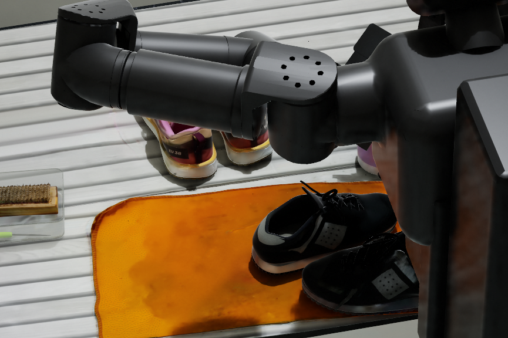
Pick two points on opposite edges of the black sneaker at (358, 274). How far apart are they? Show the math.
True size: about 10.0 cm
Endpoints: (356, 247), (363, 315)
Size in the image = sqrt((363 - 356)^2 + (315 - 247)^2) = 68 px
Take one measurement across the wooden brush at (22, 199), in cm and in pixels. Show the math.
True size: about 4.7 cm
Endpoints: (22, 185), (23, 215)
Size in the image = sqrt((23 - 22)^2 + (215 - 185)^2) = 30 px
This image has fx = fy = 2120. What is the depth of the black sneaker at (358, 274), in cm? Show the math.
Distance from the camera = focal length * true size / size in the image = 2120 * 10.0 / 68 = 311.8 cm
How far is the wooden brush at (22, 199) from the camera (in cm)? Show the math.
Distance from the camera = focal length * true size / size in the image = 2120 * 4.7 / 30 = 332.1 cm
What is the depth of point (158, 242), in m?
3.21
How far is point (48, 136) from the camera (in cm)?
340.3
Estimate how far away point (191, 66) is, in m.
2.64
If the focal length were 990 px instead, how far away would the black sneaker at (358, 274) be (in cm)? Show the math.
Distance from the camera = focal length * true size / size in the image = 990 * 10.0 / 68 = 145.6 cm
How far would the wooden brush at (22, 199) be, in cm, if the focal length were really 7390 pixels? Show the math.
Distance from the camera = focal length * true size / size in the image = 7390 * 4.7 / 30 = 1157.8 cm
